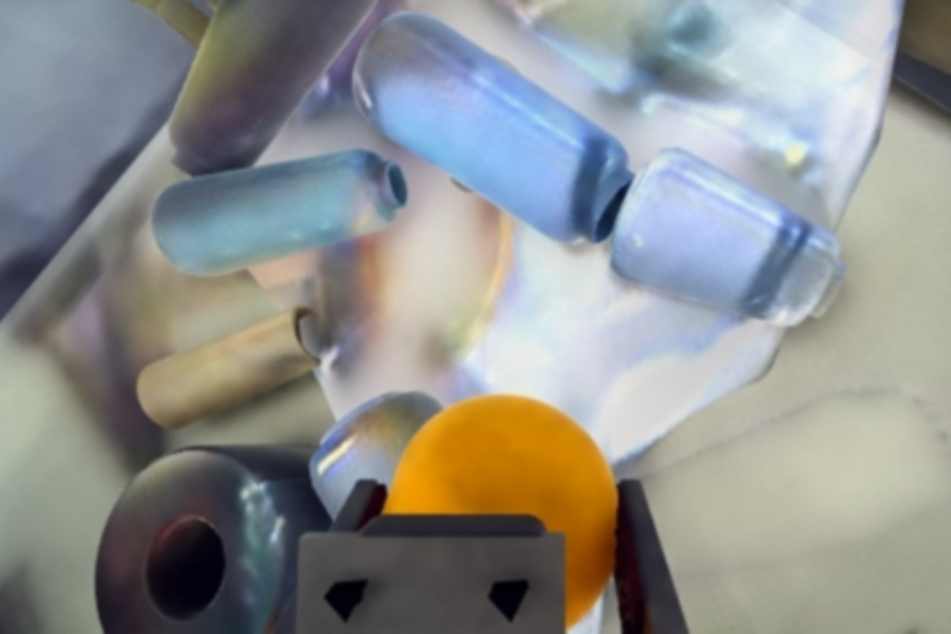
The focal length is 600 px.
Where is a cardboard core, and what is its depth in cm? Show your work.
Location: (265, 353)
Opposite edges: (217, 336), (244, 401)
Size in pixels = √((244 − 217)² + (401 − 336)²) = 70 px
True size ≈ 3.2 cm
Distance from the camera = focal length × true size ÷ size in pixels = 600 × 3.2 ÷ 70 = 27.4 cm
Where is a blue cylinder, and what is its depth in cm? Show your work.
Location: (502, 127)
Opposite edges: (457, 181), (526, 78)
Size in pixels = √((526 − 457)² + (181 − 78)²) = 124 px
True size ≈ 4.9 cm
Distance from the camera = focal length × true size ÷ size in pixels = 600 × 4.9 ÷ 124 = 23.7 cm
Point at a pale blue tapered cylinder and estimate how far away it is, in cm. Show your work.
Location: (680, 206)
Opposite edges: (623, 199), (830, 302)
Size in pixels = √((830 − 623)² + (302 − 199)²) = 231 px
True size ≈ 8.0 cm
Distance from the camera = focal length × true size ÷ size in pixels = 600 × 8.0 ÷ 231 = 20.8 cm
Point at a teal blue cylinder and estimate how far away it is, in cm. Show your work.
Location: (221, 210)
Opposite edges: (153, 235), (406, 191)
Size in pixels = √((406 − 153)² + (235 − 191)²) = 257 px
True size ≈ 11.5 cm
Distance from the camera = focal length × true size ÷ size in pixels = 600 × 11.5 ÷ 257 = 26.8 cm
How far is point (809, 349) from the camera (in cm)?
22.9
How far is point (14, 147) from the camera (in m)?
0.32
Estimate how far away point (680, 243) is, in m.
0.20
